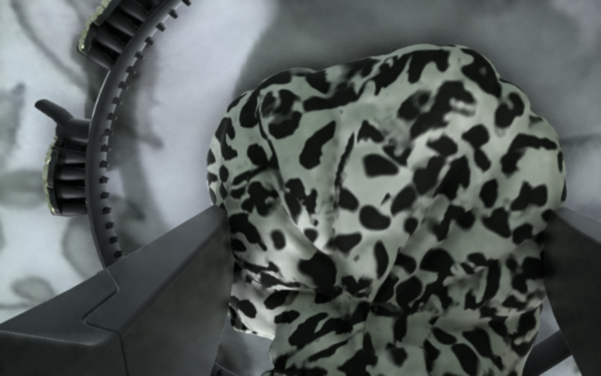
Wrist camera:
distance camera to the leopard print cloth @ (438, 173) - 9.7cm
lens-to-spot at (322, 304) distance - 9.9cm
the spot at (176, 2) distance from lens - 10.5cm
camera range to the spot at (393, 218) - 9.4cm
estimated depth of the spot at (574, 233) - 9.4cm
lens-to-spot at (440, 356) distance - 9.8cm
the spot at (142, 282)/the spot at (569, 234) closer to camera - the spot at (142, 282)
